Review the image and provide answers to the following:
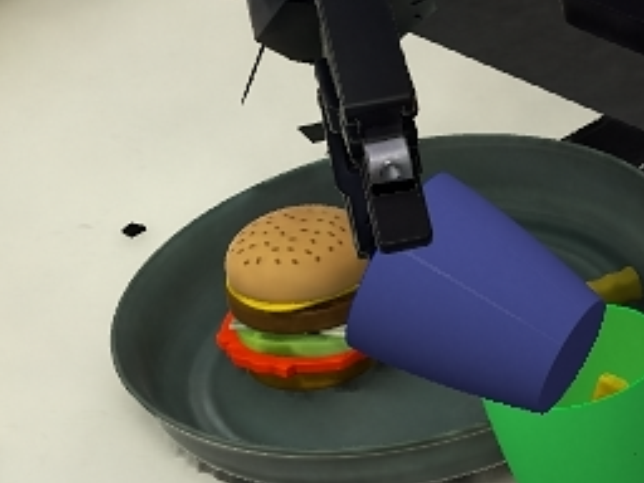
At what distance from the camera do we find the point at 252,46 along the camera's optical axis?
10.004 ft

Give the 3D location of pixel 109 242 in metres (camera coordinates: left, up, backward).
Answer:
(0.095, -0.001, -2.917)

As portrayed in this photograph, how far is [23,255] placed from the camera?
292.2 centimetres

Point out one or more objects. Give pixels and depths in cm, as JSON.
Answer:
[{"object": "blue cup", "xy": [418, 305], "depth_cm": 248.1}]

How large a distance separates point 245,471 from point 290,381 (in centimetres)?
7.5

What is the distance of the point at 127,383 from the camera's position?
273.4cm

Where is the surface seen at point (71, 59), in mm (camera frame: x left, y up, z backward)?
(118, 86, -3073)

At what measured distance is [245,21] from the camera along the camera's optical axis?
3072 mm

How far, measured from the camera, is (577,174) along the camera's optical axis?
2831 mm

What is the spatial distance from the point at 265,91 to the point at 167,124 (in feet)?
0.16

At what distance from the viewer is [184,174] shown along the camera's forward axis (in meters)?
2.96

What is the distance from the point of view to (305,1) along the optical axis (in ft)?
8.33

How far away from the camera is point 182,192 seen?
2.94 metres
